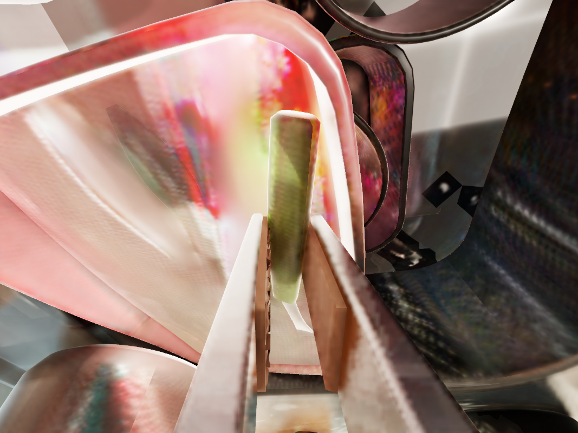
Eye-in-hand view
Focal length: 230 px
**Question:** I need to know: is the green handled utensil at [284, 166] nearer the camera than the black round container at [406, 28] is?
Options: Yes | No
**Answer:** Yes

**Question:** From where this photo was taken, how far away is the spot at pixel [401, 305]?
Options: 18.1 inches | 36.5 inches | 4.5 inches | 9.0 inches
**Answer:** 9.0 inches

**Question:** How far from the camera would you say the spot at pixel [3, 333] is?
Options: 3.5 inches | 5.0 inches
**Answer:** 5.0 inches

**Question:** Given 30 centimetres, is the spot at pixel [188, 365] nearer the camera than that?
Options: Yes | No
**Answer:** Yes

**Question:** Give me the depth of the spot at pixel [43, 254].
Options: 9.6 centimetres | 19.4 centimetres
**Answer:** 9.6 centimetres

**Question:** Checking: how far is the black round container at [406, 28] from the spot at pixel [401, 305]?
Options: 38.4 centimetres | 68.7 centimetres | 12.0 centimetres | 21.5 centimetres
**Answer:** 21.5 centimetres

